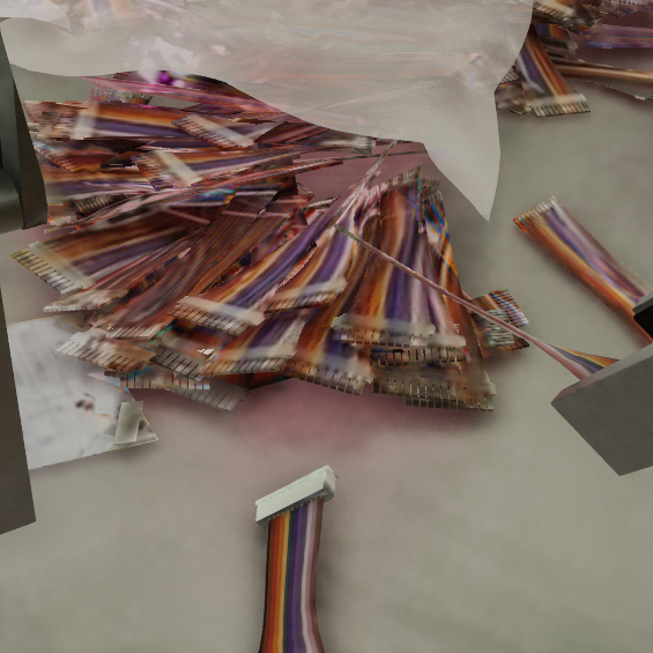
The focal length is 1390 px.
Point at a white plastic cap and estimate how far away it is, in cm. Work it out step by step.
Position in the image: (321, 484)
Endpoints: (255, 519), (338, 477)
Size in the image = √((338 - 255)² + (519 - 477)²) = 93 px
Actual size ≈ 2.3 cm
Distance = focal length × actual size / size in the image = 1390 × 2.3 / 93 = 34.4 cm
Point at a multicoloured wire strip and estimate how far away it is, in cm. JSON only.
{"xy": [580, 369], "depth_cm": 30.3}
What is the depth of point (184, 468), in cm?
36.9
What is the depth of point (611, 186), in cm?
52.3
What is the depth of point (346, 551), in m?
0.346
